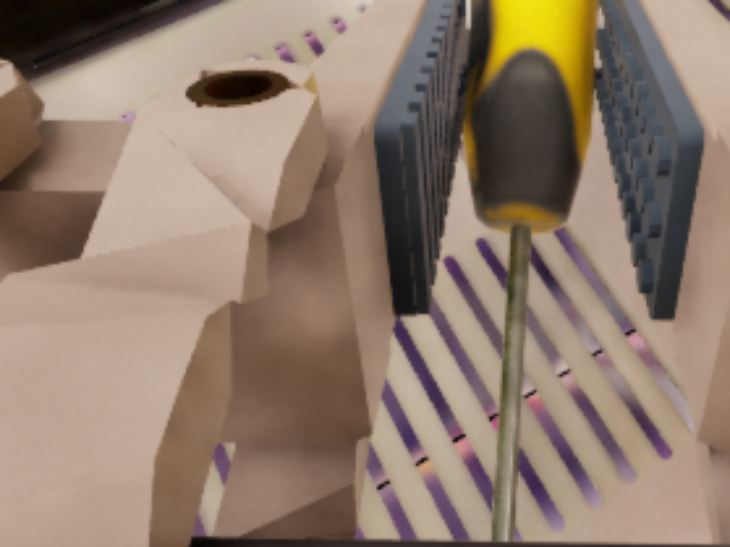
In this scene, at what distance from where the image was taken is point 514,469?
0.089 metres

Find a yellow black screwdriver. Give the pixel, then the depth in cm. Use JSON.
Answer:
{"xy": [516, 40], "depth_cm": 9.2}

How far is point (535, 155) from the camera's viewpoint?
0.293 ft

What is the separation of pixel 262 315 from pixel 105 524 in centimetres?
2.8

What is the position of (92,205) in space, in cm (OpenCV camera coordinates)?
(-1.5, -0.4, 4.6)

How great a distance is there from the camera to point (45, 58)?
0.192 meters

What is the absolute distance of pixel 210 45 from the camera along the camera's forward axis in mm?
181

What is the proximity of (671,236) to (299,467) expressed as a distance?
0.034 meters

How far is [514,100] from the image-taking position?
90 mm

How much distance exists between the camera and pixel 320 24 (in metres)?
0.178

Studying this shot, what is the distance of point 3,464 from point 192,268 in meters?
0.010

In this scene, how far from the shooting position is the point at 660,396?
12.5 cm

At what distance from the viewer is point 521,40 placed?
0.091 m

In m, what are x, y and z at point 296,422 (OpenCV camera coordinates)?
(-0.004, 0.011, 0.054)
